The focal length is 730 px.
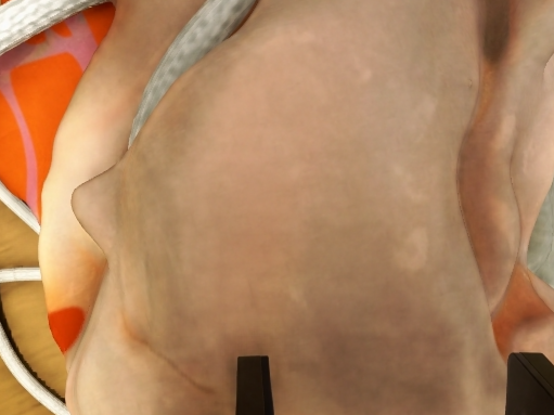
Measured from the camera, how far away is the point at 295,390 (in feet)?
0.584

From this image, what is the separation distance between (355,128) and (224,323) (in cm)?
5.5

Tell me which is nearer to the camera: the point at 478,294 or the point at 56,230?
the point at 478,294

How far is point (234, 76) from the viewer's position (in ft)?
0.536

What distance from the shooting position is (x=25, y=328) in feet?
1.007

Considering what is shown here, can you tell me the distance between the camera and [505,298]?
0.215 metres

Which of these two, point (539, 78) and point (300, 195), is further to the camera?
point (539, 78)

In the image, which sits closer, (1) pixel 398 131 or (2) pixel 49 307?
(1) pixel 398 131

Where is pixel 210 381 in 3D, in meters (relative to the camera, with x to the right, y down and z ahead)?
(-0.016, 0.042, 0.178)

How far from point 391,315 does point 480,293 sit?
1.00 inches

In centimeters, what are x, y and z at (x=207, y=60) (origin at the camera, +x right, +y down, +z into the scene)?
(-1.6, -3.4, 17.0)

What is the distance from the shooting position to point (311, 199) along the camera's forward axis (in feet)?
0.552

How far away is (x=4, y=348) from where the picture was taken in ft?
0.983

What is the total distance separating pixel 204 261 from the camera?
6.68 inches

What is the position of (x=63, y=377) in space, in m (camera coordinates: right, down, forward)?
(-0.091, 0.072, 0.312)

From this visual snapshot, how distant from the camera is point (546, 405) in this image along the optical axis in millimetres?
145

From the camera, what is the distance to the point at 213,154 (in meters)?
0.165

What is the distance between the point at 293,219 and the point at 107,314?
0.061 meters

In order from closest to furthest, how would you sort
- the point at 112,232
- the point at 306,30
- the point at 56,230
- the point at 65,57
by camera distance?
the point at 306,30
the point at 112,232
the point at 56,230
the point at 65,57

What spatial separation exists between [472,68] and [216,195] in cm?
7.5

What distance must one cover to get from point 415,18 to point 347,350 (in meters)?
0.082

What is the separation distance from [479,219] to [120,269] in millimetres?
97

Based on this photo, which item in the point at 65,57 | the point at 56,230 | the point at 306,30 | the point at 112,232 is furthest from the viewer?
the point at 65,57
